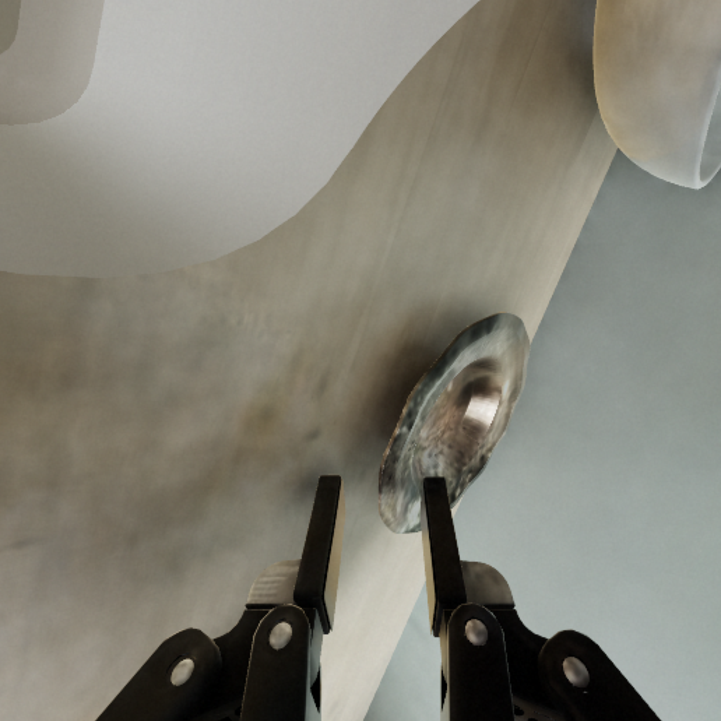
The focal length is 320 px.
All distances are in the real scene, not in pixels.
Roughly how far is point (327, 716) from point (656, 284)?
1.087 feet

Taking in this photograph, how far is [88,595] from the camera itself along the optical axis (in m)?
0.08

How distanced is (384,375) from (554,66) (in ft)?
0.42

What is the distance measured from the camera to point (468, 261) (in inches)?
4.90

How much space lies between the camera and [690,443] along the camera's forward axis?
0.15m

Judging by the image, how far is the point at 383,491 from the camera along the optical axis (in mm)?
108

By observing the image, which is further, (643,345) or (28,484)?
(643,345)

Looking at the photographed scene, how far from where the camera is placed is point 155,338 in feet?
0.22

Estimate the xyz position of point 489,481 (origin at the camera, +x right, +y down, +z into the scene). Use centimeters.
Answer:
(9.3, 8.5, 21.9)

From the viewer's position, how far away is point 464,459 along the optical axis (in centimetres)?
16.1

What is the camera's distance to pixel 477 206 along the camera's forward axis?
0.12 metres

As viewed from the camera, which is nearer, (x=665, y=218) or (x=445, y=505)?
(x=445, y=505)

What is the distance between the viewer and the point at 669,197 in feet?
0.53

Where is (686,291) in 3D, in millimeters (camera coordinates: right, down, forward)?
(171, -36, 153)

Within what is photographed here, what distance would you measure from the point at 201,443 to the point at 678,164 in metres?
0.17

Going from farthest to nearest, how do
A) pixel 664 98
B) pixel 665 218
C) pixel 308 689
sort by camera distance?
pixel 665 218, pixel 664 98, pixel 308 689
